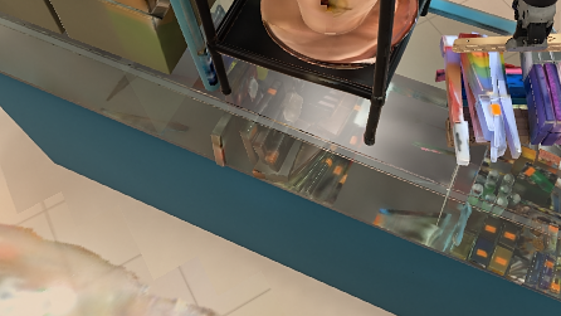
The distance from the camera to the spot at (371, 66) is 0.90 m.
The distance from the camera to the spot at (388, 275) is 1.46 m.
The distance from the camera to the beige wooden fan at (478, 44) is 0.89 m.
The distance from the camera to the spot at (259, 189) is 1.36 m.
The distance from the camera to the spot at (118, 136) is 1.52 m.
